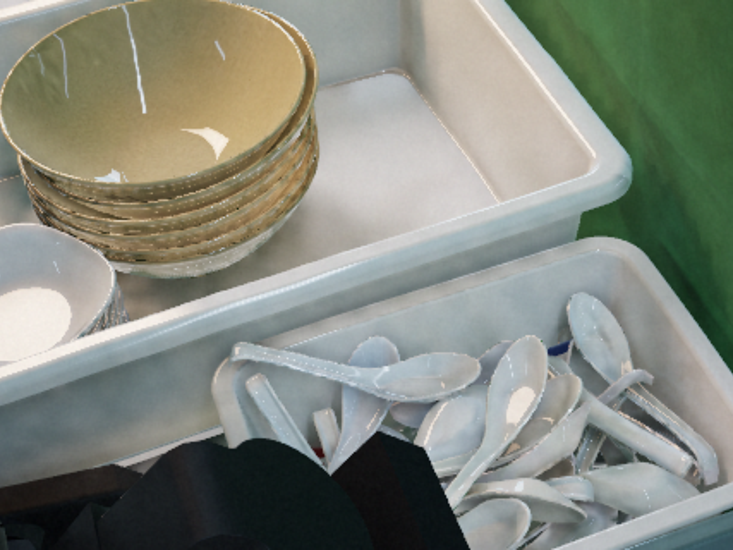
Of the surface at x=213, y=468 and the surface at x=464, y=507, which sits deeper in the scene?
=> The surface at x=464, y=507
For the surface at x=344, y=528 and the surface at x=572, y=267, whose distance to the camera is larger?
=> The surface at x=572, y=267
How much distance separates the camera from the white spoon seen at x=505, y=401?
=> Around 859 mm
